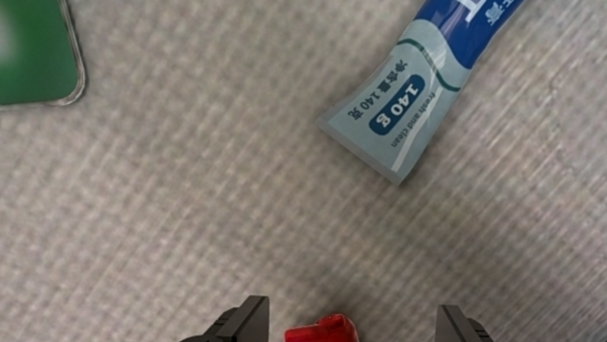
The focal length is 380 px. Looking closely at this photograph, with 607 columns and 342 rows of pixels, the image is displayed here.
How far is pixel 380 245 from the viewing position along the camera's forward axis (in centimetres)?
22.0

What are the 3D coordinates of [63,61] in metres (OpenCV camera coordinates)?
(-0.115, -0.052, 0.216)

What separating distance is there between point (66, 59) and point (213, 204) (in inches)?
3.87

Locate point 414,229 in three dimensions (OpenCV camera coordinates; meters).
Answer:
(0.068, 0.035, 0.217)

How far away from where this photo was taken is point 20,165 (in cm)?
23.2

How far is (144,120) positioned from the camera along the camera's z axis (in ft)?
0.72

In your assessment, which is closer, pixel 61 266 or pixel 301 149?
pixel 301 149

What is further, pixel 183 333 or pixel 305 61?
pixel 183 333

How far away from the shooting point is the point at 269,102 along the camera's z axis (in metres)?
0.21

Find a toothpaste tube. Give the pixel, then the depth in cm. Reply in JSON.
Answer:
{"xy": [384, 128], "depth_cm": 18.7}

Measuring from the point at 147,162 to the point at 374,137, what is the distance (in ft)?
0.41

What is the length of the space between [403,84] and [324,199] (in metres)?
0.08

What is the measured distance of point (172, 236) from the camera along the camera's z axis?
232 millimetres

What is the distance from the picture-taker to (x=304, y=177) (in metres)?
0.22

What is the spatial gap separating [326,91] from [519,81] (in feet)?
0.35

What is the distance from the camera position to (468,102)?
201 millimetres

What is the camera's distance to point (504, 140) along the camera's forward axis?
0.20 m
